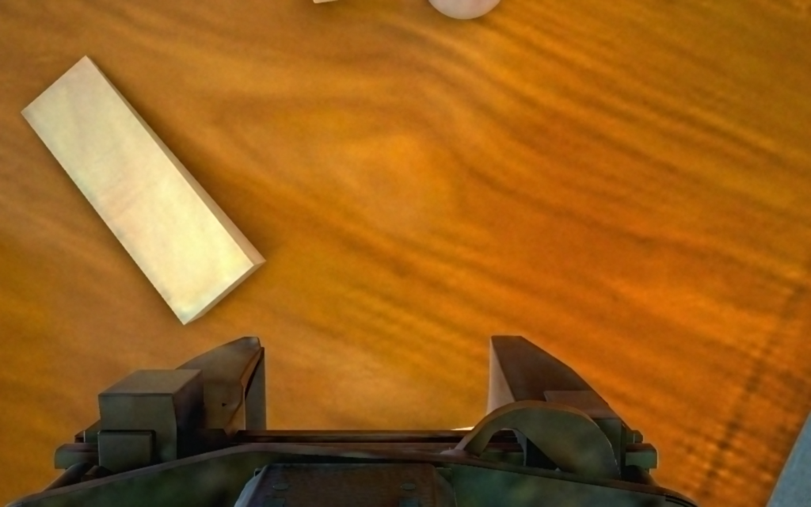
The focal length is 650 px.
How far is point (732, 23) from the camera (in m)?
0.222
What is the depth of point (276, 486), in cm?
8.3
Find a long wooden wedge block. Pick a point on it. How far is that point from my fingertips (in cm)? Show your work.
Where the fingertips would meet: at (377, 393), depth ~ 15.6 cm
Long wooden wedge block: at (118, 172), depth ~ 21.3 cm
Ahead = object depth - fingertip depth = 21.3 - 15.6 = 5.7 cm
Right of the fingertips ~ -8.7 cm
Down from the fingertips ~ -6.0 cm
Distance = sqrt(ahead**2 + right**2 + down**2) = sqrt(5.7**2 + (-8.7)**2 + (-6.0)**2) = 12.0 cm
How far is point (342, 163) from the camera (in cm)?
22.3
